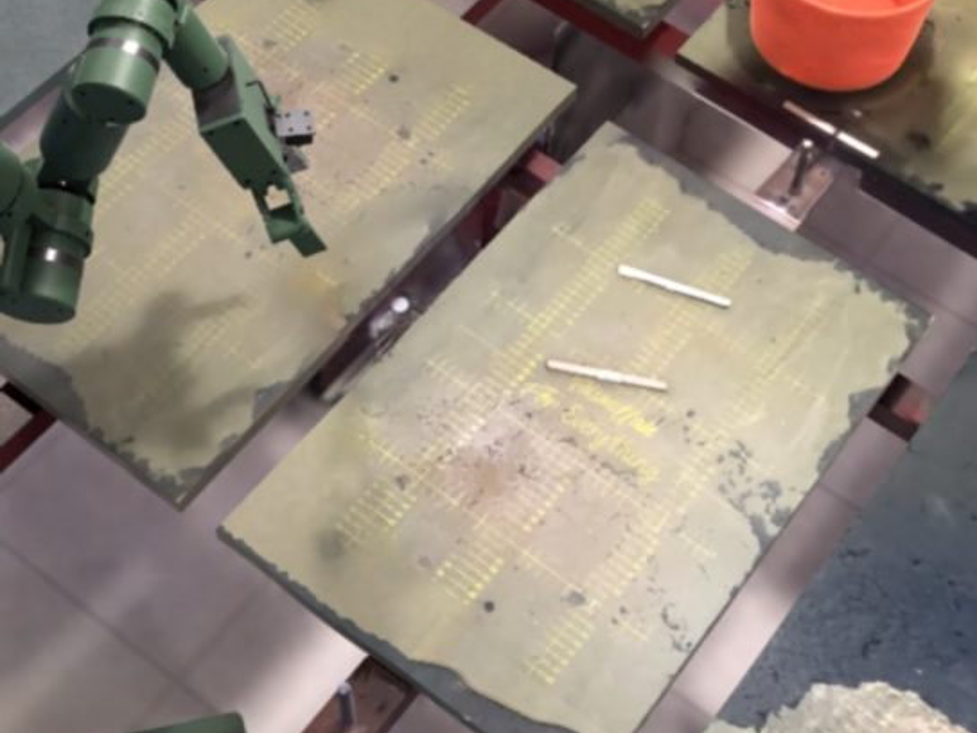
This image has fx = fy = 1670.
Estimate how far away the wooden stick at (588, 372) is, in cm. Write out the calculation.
Real size ≈ 12.5 cm
Edge pixels: (544, 364), (667, 388)
Size in pixels = sqrt((667 - 544)^2 + (388 - 364)^2) = 125 px
Distance from the camera = focal length * real size / size in pixels = 1670 * 12.5 / 125 = 167.0 cm
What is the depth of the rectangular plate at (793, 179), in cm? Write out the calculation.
Real size ≈ 6.1 cm
Edge pixels: (778, 167), (820, 201)
Size in pixels = sqrt((820 - 778)^2 + (201 - 167)^2) = 54 px
Distance from the camera = focal length * real size / size in pixels = 1670 * 6.1 / 54 = 188.6 cm
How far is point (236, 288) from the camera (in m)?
1.70
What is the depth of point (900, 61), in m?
1.91
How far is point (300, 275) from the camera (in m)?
1.72
